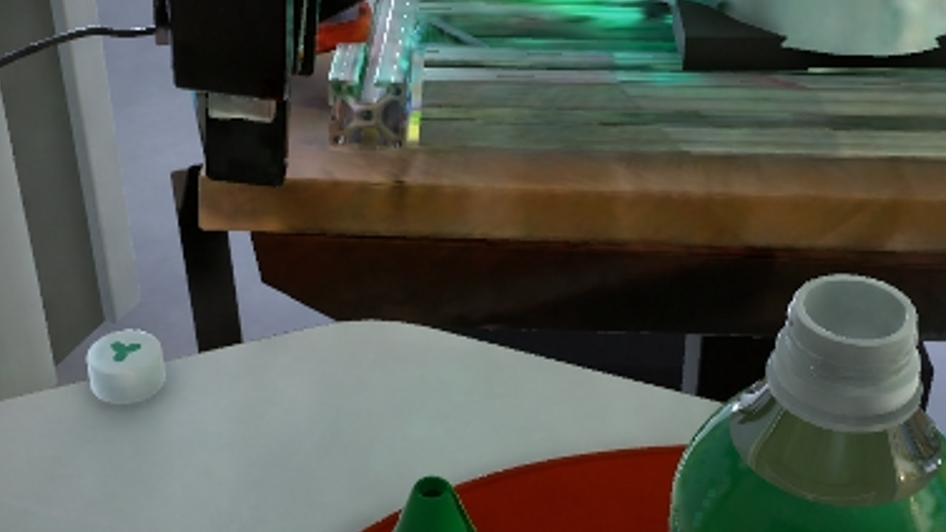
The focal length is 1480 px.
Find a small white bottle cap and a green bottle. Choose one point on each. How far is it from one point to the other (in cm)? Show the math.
Small white bottle cap: pixel (124, 357), depth ~ 60.4 cm
Green bottle: pixel (861, 503), depth ~ 30.6 cm
Offset in the image plane ~ 22.3 cm
Depth offset = 60.4 - 30.6 = 29.8 cm
Distance = sqrt(offset in the image plane**2 + depth offset**2) = sqrt(22.3**2 + 29.8**2) = 37.2 cm
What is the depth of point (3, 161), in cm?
154.2
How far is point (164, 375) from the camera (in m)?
0.615
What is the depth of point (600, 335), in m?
1.445
